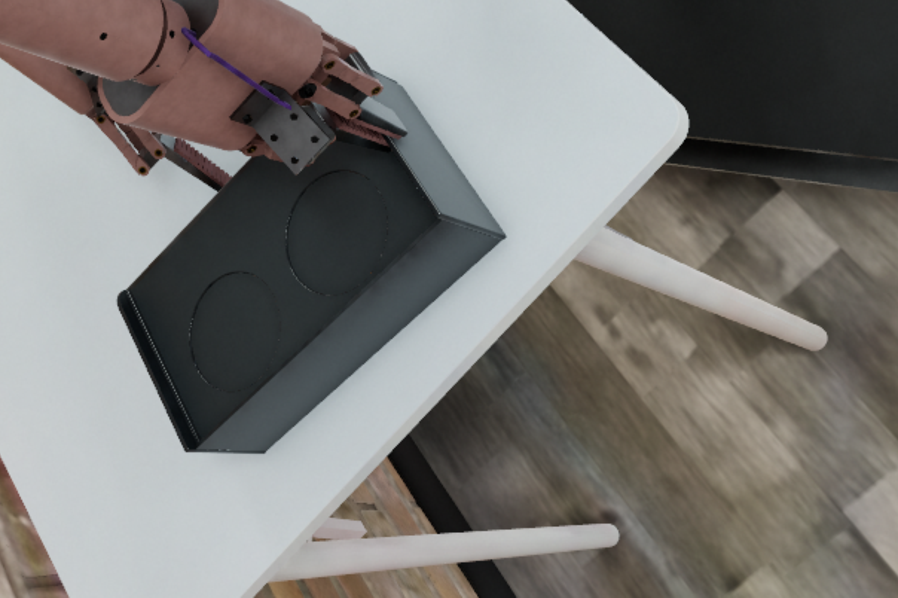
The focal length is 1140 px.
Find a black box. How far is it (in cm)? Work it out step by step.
Position in the image: (263, 278)
Edges: (159, 394), (441, 141)
Apparent size = √((441 − 159)² + (394 − 141)²) = 379 px
Real size ≈ 26.0 cm
Distance from the camera = focal length × real size / apparent size = 1140 × 26.0 / 379 = 78.2 cm
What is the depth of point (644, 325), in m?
1.46
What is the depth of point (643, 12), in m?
1.16
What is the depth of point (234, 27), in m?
0.53
